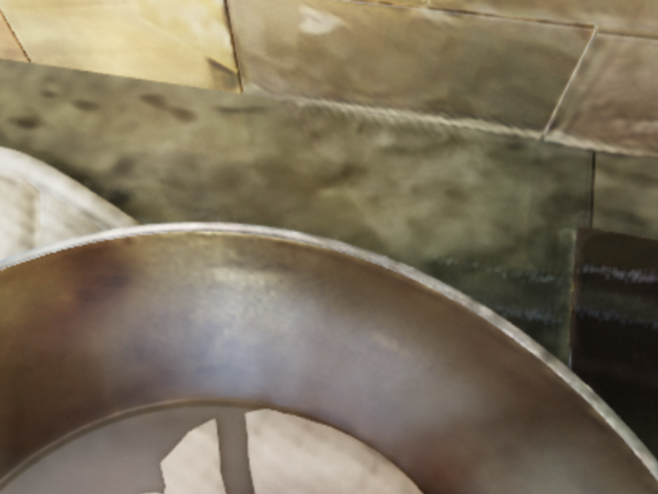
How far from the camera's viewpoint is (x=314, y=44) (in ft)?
0.62

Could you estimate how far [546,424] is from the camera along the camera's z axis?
5.38 inches

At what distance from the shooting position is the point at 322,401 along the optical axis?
16.1 cm

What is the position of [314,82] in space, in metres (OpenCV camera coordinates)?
(-0.005, -0.051, 0.204)

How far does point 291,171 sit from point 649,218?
0.340 feet

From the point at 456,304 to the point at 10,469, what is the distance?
0.11 m

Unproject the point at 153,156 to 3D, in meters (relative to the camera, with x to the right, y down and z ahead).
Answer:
(-0.055, -0.028, 0.207)

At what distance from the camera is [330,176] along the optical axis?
203 millimetres

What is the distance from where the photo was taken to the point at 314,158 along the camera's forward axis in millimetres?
206

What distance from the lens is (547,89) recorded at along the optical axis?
0.613 feet

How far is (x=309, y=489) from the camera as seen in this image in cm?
15.5

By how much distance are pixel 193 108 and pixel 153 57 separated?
0.02 metres

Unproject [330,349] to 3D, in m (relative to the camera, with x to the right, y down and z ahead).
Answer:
(0.000, 0.024, 0.156)

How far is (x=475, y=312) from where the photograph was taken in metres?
0.13

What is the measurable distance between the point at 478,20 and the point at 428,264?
0.218 feet

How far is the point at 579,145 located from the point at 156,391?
14.1cm

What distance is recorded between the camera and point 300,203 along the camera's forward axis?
199mm

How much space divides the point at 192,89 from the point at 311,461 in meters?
0.12
